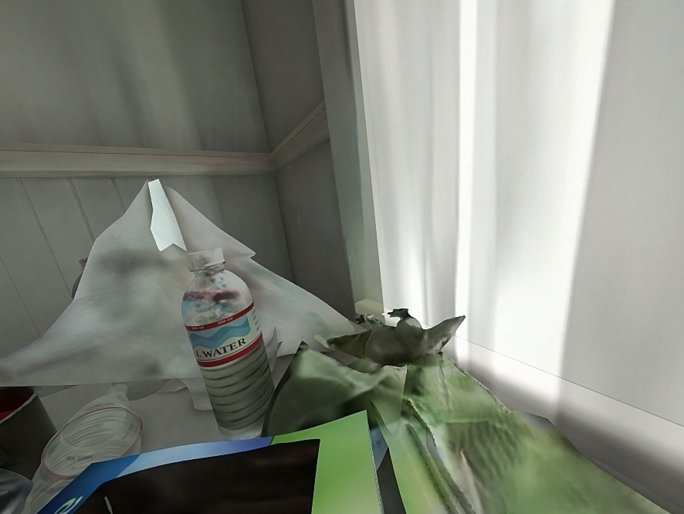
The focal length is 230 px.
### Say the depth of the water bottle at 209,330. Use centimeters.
20.1 centimeters

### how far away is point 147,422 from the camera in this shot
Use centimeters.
27.6 centimeters

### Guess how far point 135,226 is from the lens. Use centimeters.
19.8 centimeters

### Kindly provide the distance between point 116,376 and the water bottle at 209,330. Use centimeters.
10.8 centimeters

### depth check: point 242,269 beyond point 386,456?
yes

